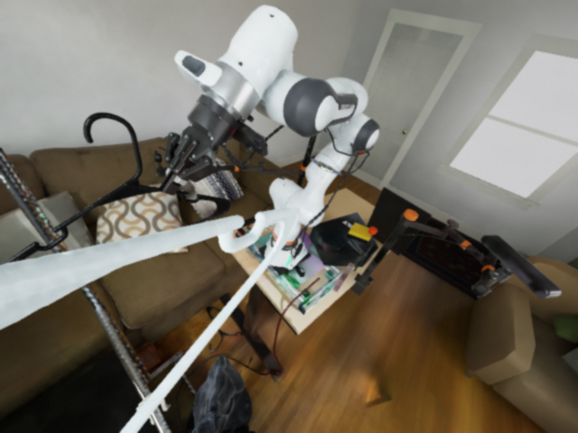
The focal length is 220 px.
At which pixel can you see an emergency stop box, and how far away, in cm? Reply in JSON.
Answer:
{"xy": [359, 235], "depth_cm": 108.2}

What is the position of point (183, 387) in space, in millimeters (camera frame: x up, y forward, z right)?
(-948, 1196, -583)

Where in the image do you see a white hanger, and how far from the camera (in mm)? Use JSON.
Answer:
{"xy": [46, 288], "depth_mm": 42}

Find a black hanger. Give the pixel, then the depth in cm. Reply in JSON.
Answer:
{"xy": [124, 193], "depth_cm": 33.3}

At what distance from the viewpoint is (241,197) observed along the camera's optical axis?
190.0 cm

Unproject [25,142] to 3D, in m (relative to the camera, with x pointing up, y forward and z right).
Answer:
(0.427, 1.252, -1.528)

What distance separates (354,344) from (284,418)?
66.7 centimetres

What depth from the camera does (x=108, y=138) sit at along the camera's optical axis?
1544mm

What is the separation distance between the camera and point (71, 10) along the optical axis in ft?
3.698

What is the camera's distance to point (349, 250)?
103.5 cm

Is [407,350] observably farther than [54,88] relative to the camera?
Yes

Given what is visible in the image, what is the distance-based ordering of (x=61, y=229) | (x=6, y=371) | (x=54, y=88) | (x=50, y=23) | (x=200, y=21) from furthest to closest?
(x=200, y=21) → (x=54, y=88) → (x=50, y=23) → (x=6, y=371) → (x=61, y=229)

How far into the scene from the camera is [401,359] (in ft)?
5.171

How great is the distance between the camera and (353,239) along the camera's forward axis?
1.105m

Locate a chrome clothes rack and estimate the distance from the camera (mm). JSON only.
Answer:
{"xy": [109, 324], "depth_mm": 602}

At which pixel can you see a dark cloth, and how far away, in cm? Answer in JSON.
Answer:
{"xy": [221, 380], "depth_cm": 67.4}

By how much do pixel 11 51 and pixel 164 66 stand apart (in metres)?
0.743

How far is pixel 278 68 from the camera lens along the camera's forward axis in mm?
371

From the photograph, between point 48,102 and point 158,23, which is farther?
point 158,23

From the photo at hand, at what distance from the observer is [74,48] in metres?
1.202

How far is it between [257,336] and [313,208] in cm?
104.0

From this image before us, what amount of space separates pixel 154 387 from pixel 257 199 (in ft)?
4.566
